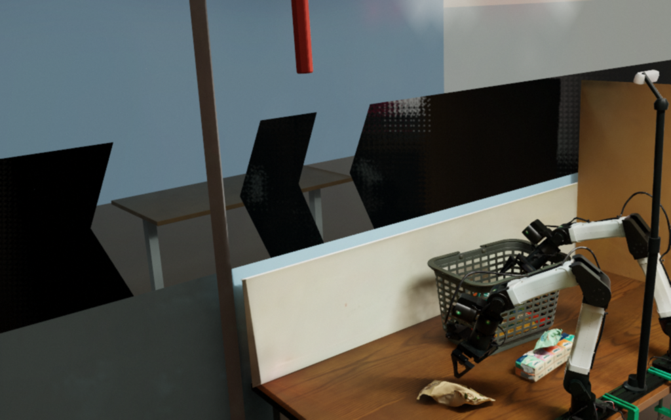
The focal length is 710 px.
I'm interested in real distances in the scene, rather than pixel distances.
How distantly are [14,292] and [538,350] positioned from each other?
60.11 inches

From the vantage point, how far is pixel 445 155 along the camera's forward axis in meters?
2.590

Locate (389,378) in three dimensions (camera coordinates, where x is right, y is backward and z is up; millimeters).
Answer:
(169, -2213, -527)

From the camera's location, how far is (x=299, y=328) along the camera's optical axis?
227.0 cm

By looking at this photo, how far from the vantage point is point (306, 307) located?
2.271m

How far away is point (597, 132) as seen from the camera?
2902 millimetres

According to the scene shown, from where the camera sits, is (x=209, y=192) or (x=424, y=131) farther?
(x=424, y=131)

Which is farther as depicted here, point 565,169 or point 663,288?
point 565,169

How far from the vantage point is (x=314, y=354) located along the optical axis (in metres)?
2.326

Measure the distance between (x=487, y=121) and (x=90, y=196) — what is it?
4.984 ft

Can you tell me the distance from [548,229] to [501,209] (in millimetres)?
395

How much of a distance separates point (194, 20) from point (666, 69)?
2455 millimetres

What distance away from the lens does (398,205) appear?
2.497m

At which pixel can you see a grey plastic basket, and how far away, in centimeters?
(438,266), 236.1 centimeters

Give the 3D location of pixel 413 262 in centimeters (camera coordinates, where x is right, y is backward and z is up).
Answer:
(27.9, -252.6, -18.6)

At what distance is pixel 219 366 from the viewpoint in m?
2.169

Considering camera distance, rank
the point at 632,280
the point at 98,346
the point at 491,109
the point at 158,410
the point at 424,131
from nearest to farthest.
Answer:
the point at 98,346 → the point at 158,410 → the point at 424,131 → the point at 491,109 → the point at 632,280

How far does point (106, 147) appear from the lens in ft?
6.017
